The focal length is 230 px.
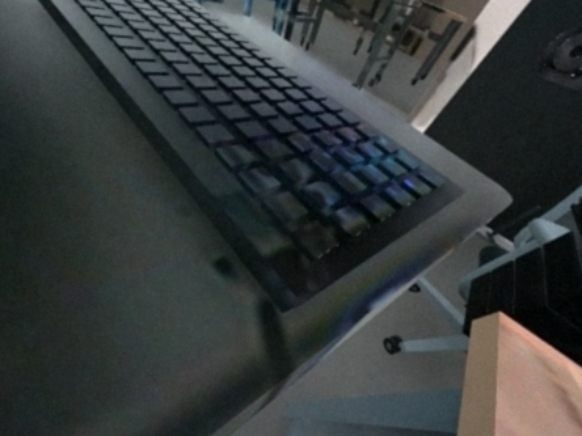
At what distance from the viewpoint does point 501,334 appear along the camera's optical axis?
0.214 meters

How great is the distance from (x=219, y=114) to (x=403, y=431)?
43.5 centimetres

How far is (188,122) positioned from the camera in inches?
4.88

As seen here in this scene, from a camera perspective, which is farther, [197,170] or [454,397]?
[454,397]

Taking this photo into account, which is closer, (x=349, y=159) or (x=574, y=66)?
(x=349, y=159)

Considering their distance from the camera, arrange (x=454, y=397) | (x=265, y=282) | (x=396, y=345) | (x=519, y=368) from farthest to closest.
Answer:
(x=396, y=345)
(x=454, y=397)
(x=519, y=368)
(x=265, y=282)

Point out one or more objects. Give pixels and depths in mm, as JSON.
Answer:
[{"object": "keyboard", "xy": [241, 114], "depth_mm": 141}]

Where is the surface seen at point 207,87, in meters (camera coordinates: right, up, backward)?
(-0.055, 0.086, -0.151)

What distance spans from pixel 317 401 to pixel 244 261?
26.86 inches

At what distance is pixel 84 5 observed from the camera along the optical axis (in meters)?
0.178

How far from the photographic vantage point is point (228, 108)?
0.142m

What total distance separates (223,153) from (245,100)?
0.062 meters

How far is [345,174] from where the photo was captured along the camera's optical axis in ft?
0.434

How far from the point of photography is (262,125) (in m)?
0.150

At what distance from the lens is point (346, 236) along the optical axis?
10.6 cm

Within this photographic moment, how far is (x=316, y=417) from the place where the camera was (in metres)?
0.542

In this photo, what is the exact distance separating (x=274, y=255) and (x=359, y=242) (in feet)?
0.138

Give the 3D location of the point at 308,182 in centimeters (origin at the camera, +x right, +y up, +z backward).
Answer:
(0.9, 1.9, -12.6)
